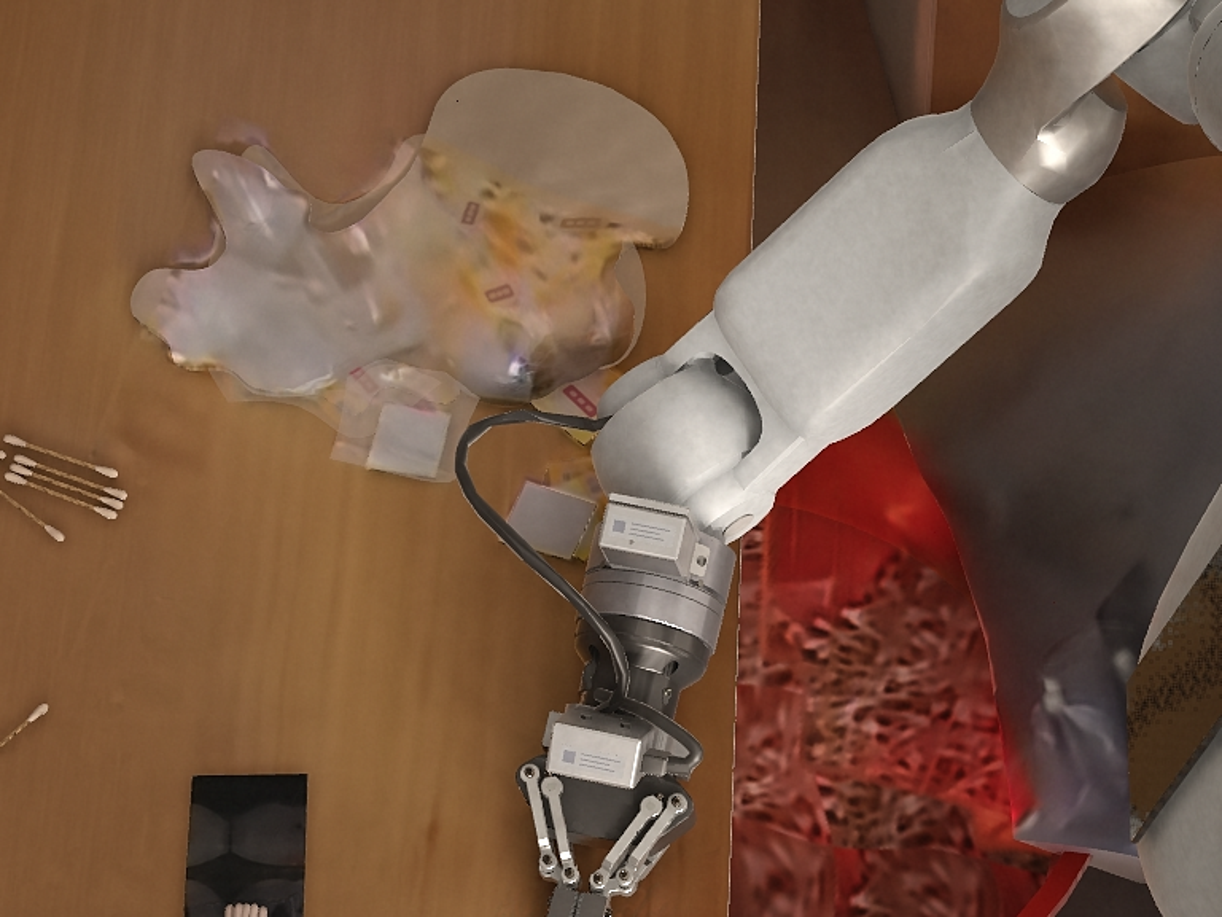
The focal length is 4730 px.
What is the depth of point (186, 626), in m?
2.531
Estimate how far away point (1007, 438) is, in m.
2.961
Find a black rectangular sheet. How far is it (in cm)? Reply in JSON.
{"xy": [234, 835], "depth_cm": 245.3}
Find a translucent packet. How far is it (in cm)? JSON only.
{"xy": [422, 437], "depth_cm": 259.3}
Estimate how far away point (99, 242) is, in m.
2.683
